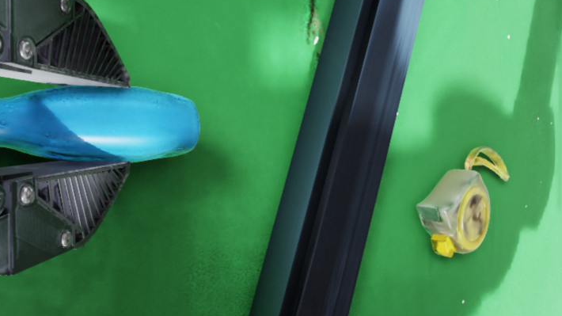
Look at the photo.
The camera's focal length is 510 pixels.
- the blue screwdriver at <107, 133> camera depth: 7.0in
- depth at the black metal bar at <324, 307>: 11.3in
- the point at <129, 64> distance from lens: 9.0in
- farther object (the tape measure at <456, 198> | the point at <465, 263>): the point at <465, 263>
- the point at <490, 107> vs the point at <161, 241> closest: the point at <161, 241>
